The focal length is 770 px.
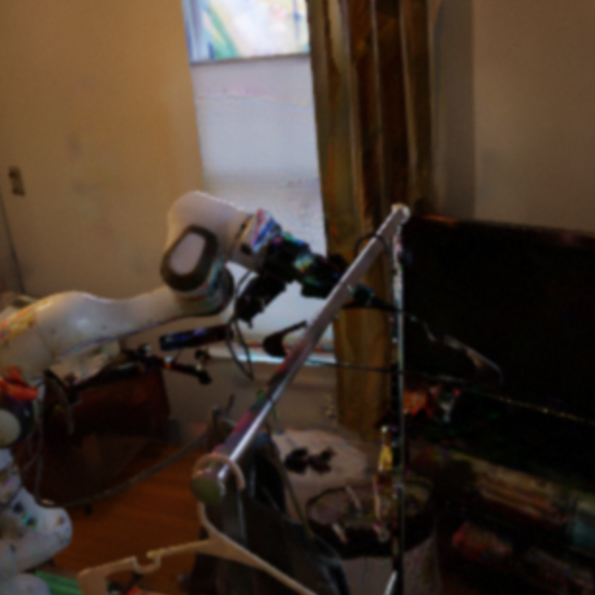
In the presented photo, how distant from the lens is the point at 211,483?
685 mm

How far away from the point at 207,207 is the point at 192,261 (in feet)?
0.321

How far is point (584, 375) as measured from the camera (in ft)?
8.111

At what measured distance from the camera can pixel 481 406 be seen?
9.220 ft

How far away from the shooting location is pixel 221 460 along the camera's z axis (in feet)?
2.328

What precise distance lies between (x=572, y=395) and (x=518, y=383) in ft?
0.577

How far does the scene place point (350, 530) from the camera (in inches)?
95.48

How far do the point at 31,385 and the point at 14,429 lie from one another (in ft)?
0.282

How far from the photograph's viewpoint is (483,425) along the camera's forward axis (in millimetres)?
2691

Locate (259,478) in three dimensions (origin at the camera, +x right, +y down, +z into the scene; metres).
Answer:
(-0.049, 0.235, 0.998)

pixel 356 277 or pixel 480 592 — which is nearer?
pixel 356 277

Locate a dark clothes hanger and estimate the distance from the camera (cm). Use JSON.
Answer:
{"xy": [489, 377], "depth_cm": 119.5}

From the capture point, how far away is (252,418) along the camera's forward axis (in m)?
0.778

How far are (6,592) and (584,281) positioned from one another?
1.791 m

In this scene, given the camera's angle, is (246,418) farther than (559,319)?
No

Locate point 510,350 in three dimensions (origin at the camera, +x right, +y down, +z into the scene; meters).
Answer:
(0.692, 0.177, 2.604)

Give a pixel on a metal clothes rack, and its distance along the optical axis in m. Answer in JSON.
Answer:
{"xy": [395, 586], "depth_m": 1.593}

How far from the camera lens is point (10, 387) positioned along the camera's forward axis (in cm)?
120.4

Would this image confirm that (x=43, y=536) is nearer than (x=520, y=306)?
Yes
